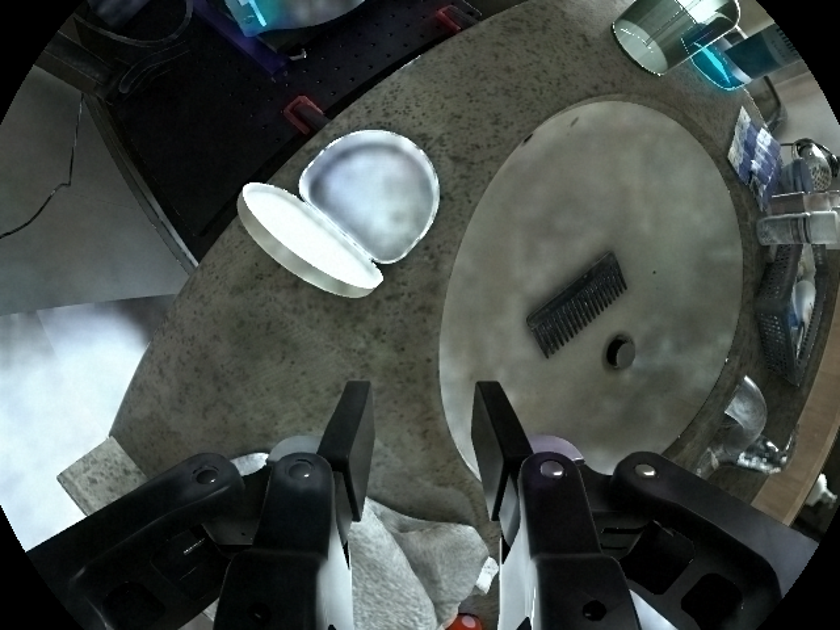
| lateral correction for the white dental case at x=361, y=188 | 1.5 inches to the left |
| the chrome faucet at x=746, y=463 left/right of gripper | right |
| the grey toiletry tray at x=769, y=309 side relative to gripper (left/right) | right |
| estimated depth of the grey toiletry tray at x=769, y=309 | 7.7 inches |
